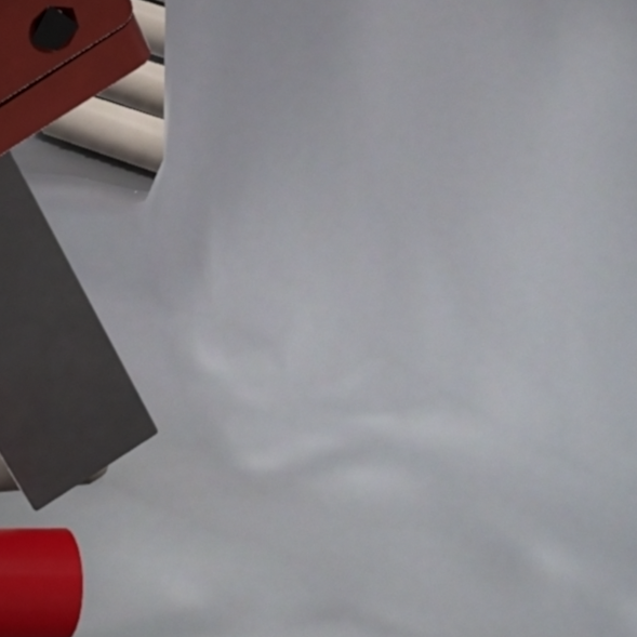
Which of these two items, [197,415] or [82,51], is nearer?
[82,51]

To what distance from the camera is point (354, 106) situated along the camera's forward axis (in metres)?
0.49

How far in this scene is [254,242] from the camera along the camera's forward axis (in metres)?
0.51

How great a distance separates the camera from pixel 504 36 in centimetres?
47.2

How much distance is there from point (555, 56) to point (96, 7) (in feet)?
0.50

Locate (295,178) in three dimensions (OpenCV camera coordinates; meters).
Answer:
(-0.003, -0.021, 0.498)

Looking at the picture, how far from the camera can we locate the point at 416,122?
48.5 centimetres

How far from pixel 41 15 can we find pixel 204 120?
16.7 cm

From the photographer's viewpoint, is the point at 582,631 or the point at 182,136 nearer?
the point at 582,631

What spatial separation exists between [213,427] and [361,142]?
0.160 feet

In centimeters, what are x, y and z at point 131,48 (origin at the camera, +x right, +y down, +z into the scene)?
(-1.9, -2.8, 33.5)

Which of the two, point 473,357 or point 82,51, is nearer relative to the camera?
point 82,51

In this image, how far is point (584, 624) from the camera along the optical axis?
0.47 meters

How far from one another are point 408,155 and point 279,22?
28mm

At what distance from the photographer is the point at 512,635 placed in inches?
18.44

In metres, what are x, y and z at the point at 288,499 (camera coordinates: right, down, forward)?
(-0.004, 0.027, 0.485)

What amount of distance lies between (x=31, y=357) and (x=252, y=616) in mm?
52

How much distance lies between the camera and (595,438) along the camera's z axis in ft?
1.66

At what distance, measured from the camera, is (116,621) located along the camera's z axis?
17.69 inches

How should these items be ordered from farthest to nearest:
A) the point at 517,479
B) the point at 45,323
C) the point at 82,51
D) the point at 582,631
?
the point at 517,479
the point at 582,631
the point at 45,323
the point at 82,51

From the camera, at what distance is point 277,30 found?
48.3 centimetres

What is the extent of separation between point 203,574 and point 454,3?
0.09m

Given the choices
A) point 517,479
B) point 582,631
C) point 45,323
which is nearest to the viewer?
point 45,323
